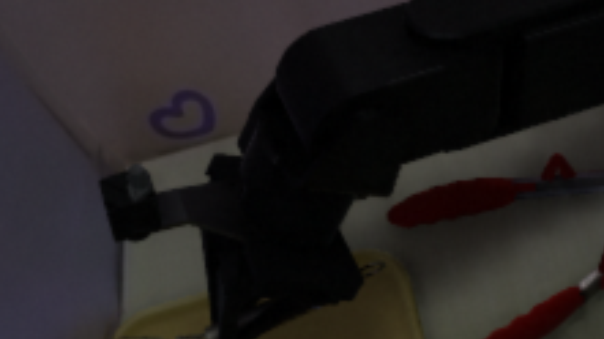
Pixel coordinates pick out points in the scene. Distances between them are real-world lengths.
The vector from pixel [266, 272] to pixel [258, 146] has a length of 2.6 inches.
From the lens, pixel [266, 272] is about 19.3 inches away.
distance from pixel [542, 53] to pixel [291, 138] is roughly 5.3 inches
